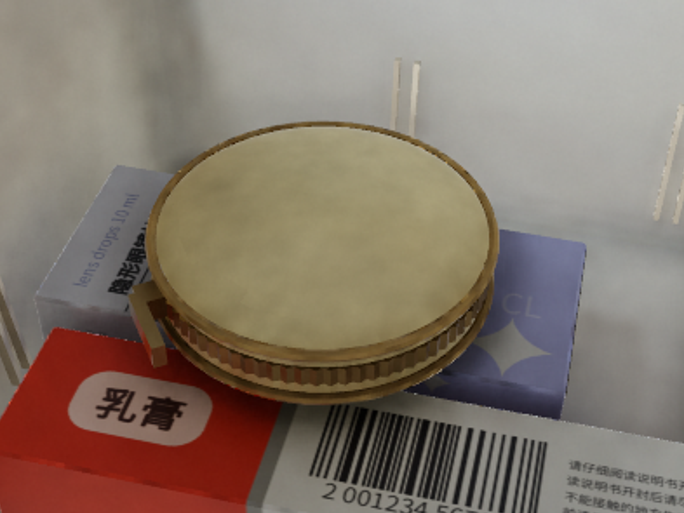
1. How far is the spot at (670, 105) located from the spot at (342, 419)?
A. 102 millimetres
B. 185 millimetres
C. 56 millimetres
A. 102 millimetres
2. Relative to the camera, is the spot at (632, 98) farther off than the spot at (559, 336)?
A. Yes
B. No
A. Yes
3. Compared with the spot at (87, 407), is the spot at (409, 14) closer to the camera?
A. Yes
B. No
B. No
4. What's the z-distance of the spot at (670, 105) from the camera?
A. 236 millimetres
B. 500 millimetres
A. 236 millimetres
